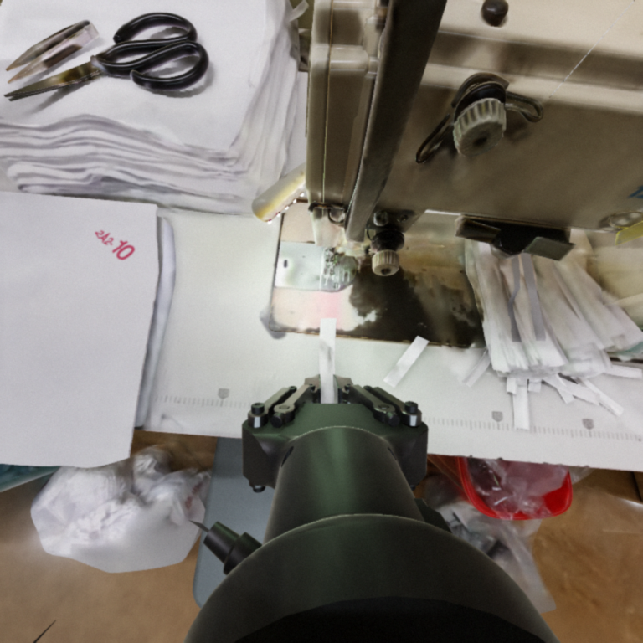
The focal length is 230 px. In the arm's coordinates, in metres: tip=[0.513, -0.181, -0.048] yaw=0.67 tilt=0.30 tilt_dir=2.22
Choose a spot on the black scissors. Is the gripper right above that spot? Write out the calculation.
Black scissors: pixel (122, 39)
Spot straight below the gripper: (325, 376)
Error right in the picture ≈ -0.233 m
Error up in the picture ≈ 0.381 m
Picture right, in the arm's axes = (cos(yaw), sin(yaw)) = (cos(0.67), sin(0.67)) = (0.784, 0.621)
Picture up, in the arm's axes = (-sin(yaw), cos(yaw)) = (-0.621, 0.784)
Move = error right · picture right + error up · picture up = -0.233 · (0.784, 0.621) + 0.381 · (-0.621, 0.784) = (-0.419, 0.154) m
New position = tip + move = (0.513, -0.181) + (-0.419, 0.154) = (0.094, -0.027) m
Distance to move = √((-0.419)² + 0.154²) = 0.446 m
Lined up (within 0.02 m)? 0.446 ≥ 0.02, so no
